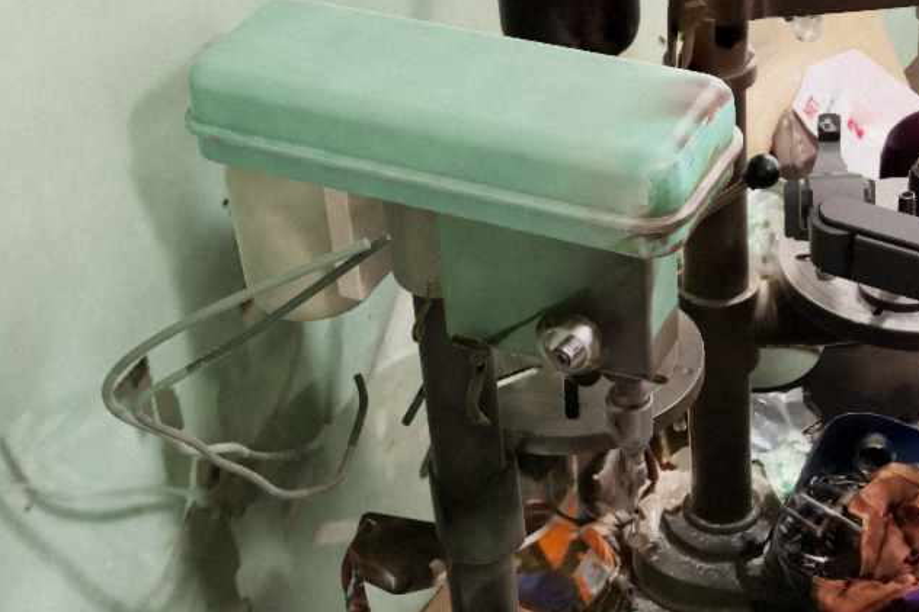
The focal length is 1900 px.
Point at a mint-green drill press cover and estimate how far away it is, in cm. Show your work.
Pixel: (310, 102)
Endpoints: (197, 57), (729, 163)
Size in pixels = √((729 - 197)² + (163 - 57)²) = 542 px
Physical size ≈ 46.2 cm
Depth = focal length · physical size / size in pixels = 1900 · 46.2 / 542 = 162.0 cm
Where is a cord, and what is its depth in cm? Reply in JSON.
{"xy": [268, 282], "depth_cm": 149.8}
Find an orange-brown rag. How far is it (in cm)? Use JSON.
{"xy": [900, 547], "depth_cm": 223.1}
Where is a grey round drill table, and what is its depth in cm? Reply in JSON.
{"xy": [557, 428], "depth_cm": 187.6}
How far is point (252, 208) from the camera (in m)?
1.675
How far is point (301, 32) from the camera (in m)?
1.643
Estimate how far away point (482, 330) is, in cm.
168.5
